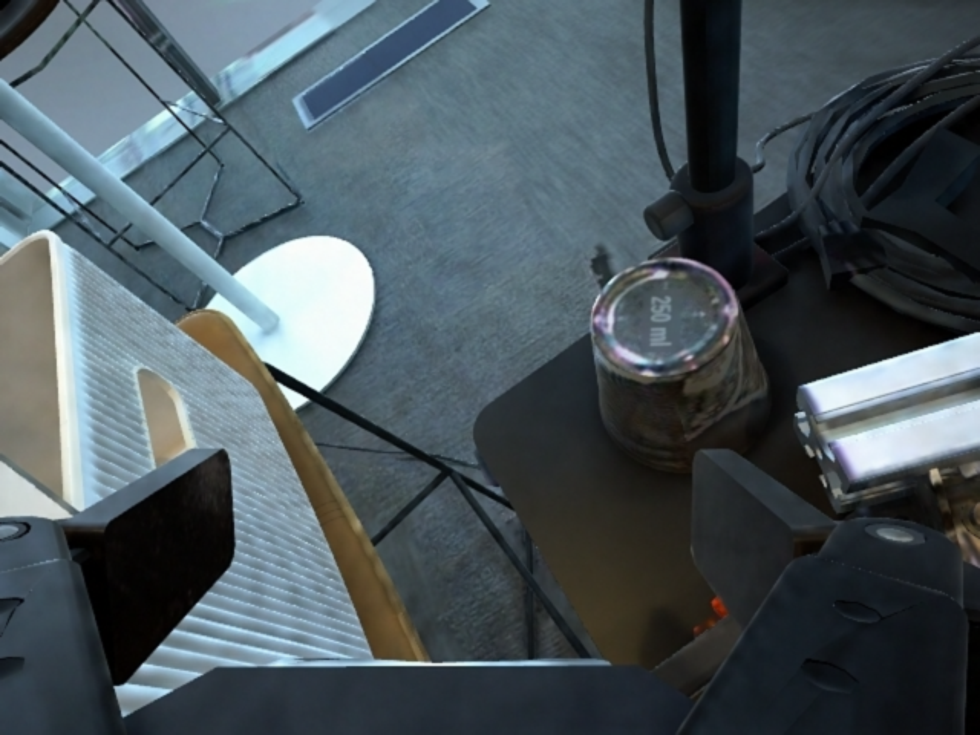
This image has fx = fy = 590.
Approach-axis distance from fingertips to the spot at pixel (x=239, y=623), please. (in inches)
2.9 inches
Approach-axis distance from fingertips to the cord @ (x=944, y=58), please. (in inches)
7.8 inches
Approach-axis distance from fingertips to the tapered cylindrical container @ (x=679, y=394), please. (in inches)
3.9 inches
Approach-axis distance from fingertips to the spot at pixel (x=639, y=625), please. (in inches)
4.3 inches
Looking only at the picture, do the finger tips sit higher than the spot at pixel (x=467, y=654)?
yep
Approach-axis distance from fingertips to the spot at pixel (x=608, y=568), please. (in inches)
5.0 inches
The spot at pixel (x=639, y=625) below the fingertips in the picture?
yep
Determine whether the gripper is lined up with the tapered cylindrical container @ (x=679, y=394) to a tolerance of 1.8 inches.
nope
